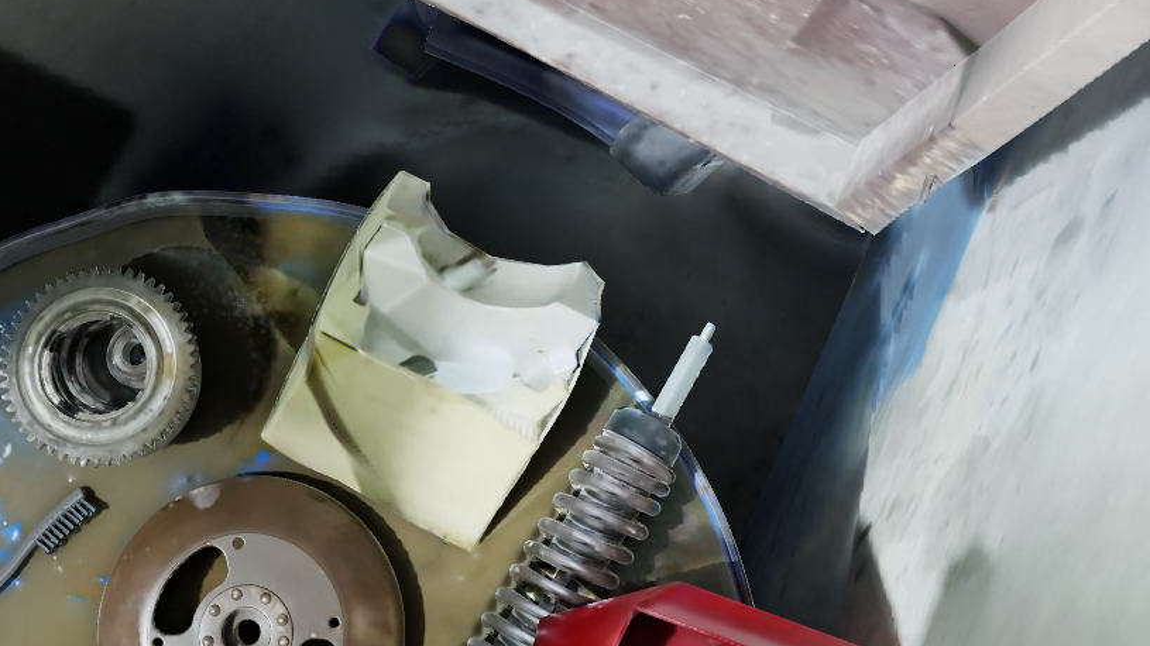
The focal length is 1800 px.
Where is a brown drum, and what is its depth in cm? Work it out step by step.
Location: (306, 538)
Opposite edges: (105, 583), (397, 583)
Span in pixels = 397 - 105 = 292 px
True span ≈ 15.4 cm
Depth = focal length × true span / span in pixels = 1800 × 15.4 / 292 = 94.9 cm
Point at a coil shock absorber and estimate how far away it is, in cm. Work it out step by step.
Location: (580, 540)
Opposite edges: (563, 492), (641, 540)
Span in pixels = √((641 - 563)² + (540 - 492)²) = 92 px
True span ≈ 4.8 cm
Depth = focal length × true span / span in pixels = 1800 × 4.8 / 92 = 93.9 cm
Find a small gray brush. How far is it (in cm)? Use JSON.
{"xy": [86, 508], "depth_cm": 96.8}
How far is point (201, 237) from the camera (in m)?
1.01
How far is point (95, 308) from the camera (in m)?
0.93
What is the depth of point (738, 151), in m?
1.03
